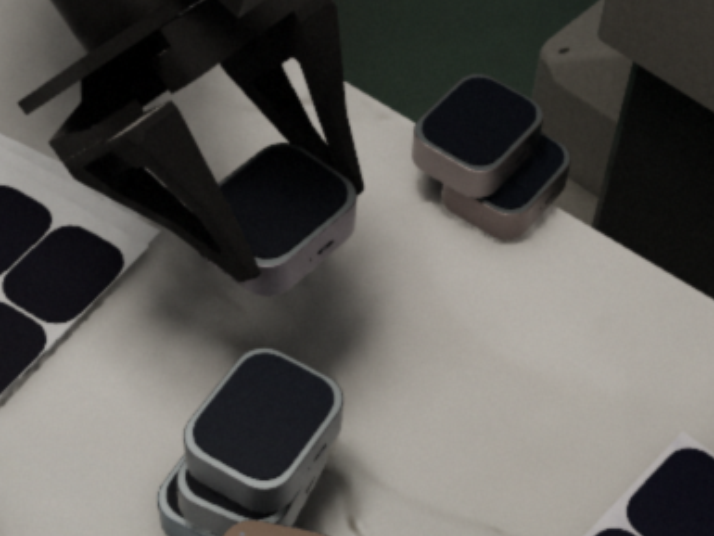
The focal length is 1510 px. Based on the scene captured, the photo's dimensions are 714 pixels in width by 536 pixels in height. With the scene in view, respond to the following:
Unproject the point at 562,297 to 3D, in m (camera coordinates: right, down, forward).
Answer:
(0.096, 0.014, 0.703)

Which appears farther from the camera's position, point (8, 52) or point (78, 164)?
point (8, 52)

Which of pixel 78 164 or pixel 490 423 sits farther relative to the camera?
pixel 490 423

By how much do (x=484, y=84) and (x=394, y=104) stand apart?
1089mm

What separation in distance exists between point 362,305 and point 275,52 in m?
0.155

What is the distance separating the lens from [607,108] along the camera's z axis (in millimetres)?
1319

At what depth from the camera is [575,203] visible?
1392mm

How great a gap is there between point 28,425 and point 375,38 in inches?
50.77

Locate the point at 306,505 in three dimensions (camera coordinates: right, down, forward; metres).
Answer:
(-0.021, 0.099, 0.630)

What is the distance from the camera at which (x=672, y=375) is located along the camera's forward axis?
0.678m

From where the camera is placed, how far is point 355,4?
191.5 centimetres

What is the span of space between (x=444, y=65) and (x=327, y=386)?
1305mm

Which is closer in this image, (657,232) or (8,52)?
(8,52)

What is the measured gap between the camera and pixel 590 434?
0.657 m

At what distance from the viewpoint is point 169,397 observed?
661mm

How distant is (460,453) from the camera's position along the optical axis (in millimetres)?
649

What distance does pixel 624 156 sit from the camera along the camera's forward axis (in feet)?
3.611
